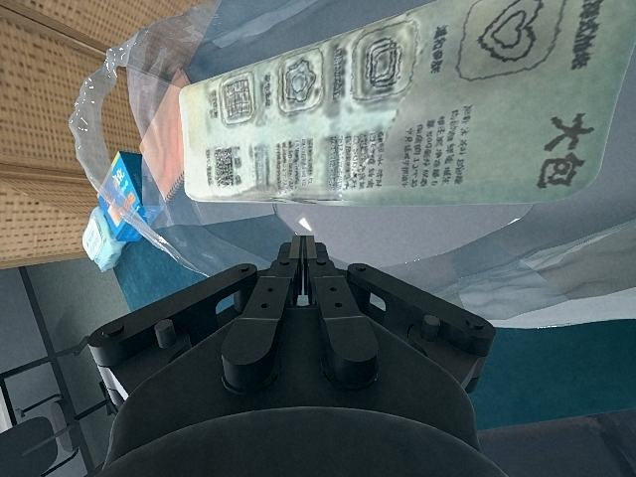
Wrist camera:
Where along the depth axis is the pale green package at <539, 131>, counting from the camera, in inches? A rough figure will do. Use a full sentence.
The depth of the pale green package at <539, 131> is 4 in.
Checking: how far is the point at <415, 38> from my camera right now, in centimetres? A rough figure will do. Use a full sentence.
In camera coordinates, the point at <415, 38> has a depth of 12 cm.
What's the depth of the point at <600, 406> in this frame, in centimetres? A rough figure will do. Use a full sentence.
The estimated depth of the point at <600, 406> from the camera is 22 cm.
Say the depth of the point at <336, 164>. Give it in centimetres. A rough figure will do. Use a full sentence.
The distance from the camera to the point at <336, 164> is 14 cm.
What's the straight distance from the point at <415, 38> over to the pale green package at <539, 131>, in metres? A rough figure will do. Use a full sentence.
A straight line from the point at <415, 38> to the pale green package at <539, 131> would be 0.07 m long.
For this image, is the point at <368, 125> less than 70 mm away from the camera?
No.
